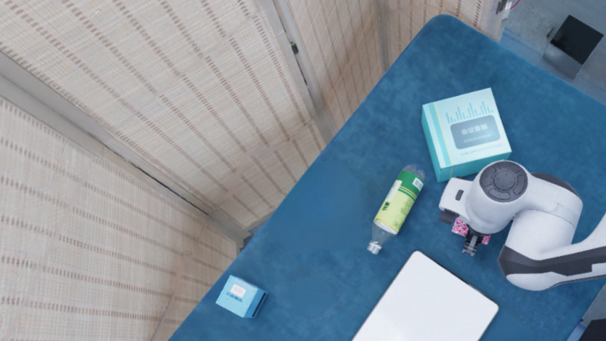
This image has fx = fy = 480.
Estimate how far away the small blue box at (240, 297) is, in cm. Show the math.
Real size ~ 7.1 cm
Opposite edges: (233, 312), (249, 282)
Size in the image = sqrt((249 - 233)**2 + (312 - 282)**2) = 34 px
Depth = focal length * real size / size in the image = 480 * 7.1 / 34 = 100.2 cm
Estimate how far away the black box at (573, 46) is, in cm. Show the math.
Real size ~ 16.0 cm
Opposite edges: (555, 34), (588, 57)
Size in the image = sqrt((588 - 555)**2 + (57 - 34)**2) = 40 px
Depth = focal length * real size / size in the image = 480 * 16.0 / 40 = 192.0 cm
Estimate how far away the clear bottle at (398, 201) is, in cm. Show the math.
Real size ~ 21.2 cm
Opposite edges: (371, 252), (416, 169)
Size in the image = sqrt((416 - 371)**2 + (252 - 169)**2) = 94 px
Depth = focal length * real size / size in the image = 480 * 21.2 / 94 = 108.3 cm
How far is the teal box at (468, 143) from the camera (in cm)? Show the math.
Real size ~ 17.9 cm
Opposite edges: (455, 96), (476, 172)
Size in the image = sqrt((476 - 455)**2 + (172 - 96)**2) = 79 px
Depth = focal length * real size / size in the image = 480 * 17.9 / 79 = 108.8 cm
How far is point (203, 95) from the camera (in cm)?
110.4
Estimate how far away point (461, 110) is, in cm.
106.5
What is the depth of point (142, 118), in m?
1.062
